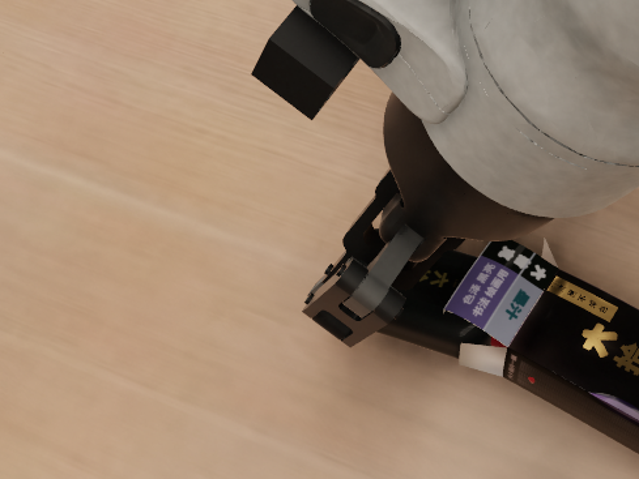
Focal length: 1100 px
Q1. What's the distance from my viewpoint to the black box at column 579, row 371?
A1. Approximately 0.49 m.

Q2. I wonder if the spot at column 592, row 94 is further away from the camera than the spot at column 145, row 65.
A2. Nope.

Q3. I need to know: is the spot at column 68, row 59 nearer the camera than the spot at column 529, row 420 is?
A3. Nope.

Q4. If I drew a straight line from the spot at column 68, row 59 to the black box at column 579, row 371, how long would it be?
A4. Approximately 0.36 m.

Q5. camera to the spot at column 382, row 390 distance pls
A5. Approximately 0.53 m.

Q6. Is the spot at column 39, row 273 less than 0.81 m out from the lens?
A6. Yep.

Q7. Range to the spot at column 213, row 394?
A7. Approximately 0.54 m.

